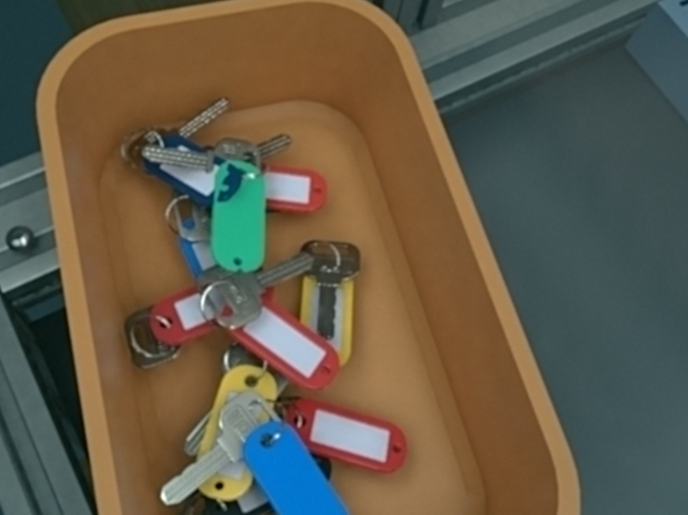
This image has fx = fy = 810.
How far apart are the orange tray @ 240,455 and the spot at 49,361 in real space, point to point? Answer in mm. Answer: Approximately 142 mm.
Depth of the orange tray @ 240,455 from the viewer? Answer in mm. Answer: I'd say 298 mm.
Distance between the spot at 339,121 and the spot at 94,246 please
Answer in mm. Answer: About 138 mm apart.
Which is closer: the spot at 49,361, the spot at 127,36? Answer: Looks like the spot at 127,36.
